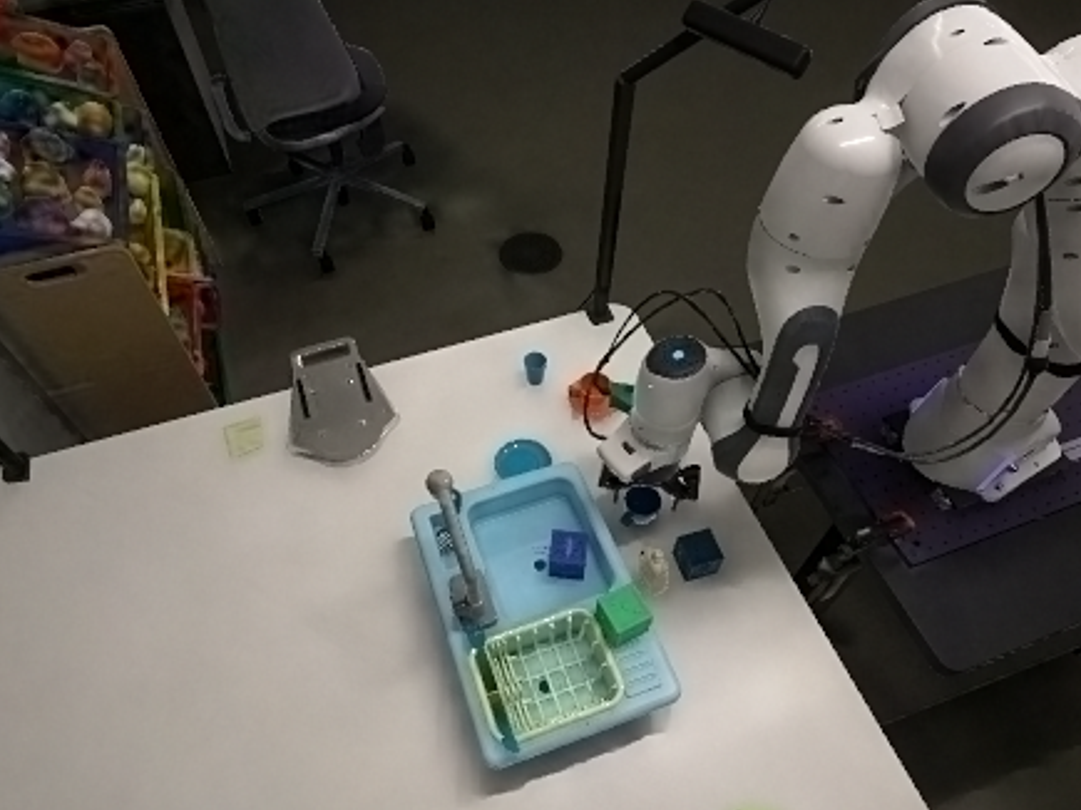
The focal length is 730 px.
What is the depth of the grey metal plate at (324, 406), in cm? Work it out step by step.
Physical span ≈ 17.8 cm
Opposite edges: (288, 430), (374, 379)
Span in pixels = √((374 − 288)² + (430 − 379)²) = 100 px
Distance = focal length × physical span ÷ span in pixels = 730 × 17.8 ÷ 100 = 129.9 cm
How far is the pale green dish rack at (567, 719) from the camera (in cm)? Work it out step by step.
Physical span ≈ 18.0 cm
Opposite edges: (479, 699), (610, 651)
Span in pixels = √((610 − 479)² + (699 − 651)²) = 140 px
Distance = focal length × physical span ÷ span in pixels = 730 × 18.0 ÷ 140 = 93.9 cm
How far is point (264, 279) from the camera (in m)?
2.449
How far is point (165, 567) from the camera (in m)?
1.153
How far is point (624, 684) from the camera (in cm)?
94.1
